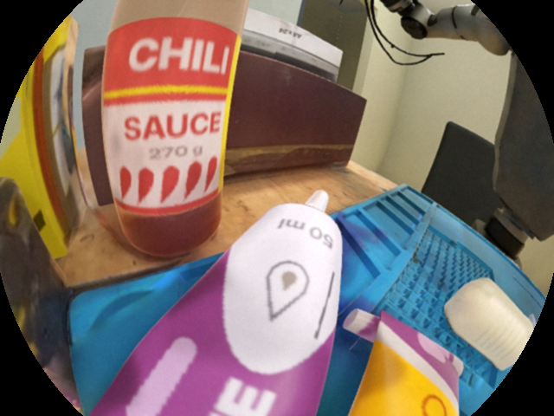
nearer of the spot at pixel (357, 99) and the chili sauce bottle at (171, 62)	The chili sauce bottle at (171, 62)
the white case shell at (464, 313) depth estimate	4 cm
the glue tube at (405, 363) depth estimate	3 cm
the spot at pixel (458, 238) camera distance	12 cm
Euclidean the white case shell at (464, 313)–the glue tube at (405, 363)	5 cm
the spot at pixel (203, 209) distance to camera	7 cm
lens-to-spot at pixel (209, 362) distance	3 cm
